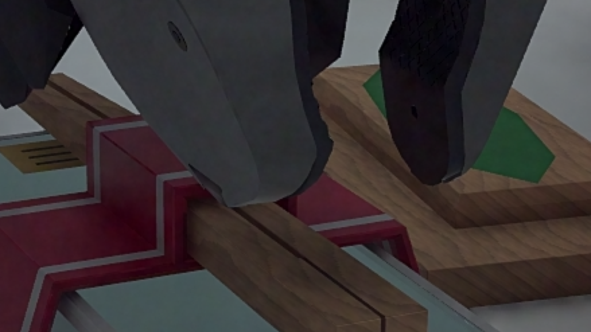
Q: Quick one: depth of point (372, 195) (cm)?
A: 53.4
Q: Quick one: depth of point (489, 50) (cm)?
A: 33.0
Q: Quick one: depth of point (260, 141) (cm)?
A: 29.7
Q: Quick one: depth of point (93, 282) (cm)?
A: 36.5
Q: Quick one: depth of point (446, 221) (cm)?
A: 51.7
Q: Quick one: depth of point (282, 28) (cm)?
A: 29.4
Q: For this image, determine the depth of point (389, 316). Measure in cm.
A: 32.7
